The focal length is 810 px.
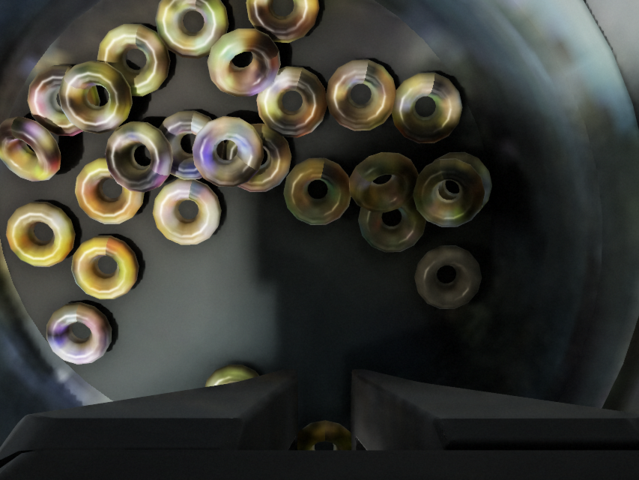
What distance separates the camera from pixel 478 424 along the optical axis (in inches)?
2.52

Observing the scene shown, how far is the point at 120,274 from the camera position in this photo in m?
0.137

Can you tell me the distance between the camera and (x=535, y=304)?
0.132 meters

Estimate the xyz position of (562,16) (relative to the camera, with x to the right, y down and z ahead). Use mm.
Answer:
(31, -29, 104)

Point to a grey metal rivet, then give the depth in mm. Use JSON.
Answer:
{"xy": [470, 271], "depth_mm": 137}

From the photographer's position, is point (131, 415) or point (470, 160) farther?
point (470, 160)

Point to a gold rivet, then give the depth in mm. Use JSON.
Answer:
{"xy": [27, 223], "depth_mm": 135}

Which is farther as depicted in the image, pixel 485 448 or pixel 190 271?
pixel 190 271

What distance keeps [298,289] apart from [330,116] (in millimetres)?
30

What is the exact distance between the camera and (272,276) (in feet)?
0.463

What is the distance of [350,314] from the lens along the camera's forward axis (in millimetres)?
143

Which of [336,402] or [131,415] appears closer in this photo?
[131,415]

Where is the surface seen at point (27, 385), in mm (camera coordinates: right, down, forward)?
(-51, 25, 141)

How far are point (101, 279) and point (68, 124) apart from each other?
27 mm

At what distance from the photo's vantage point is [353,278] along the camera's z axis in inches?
5.56

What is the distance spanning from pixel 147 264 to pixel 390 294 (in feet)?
0.139

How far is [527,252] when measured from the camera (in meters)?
0.134

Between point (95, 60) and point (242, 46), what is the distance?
2.6 cm

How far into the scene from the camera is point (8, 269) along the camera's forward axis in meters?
0.140
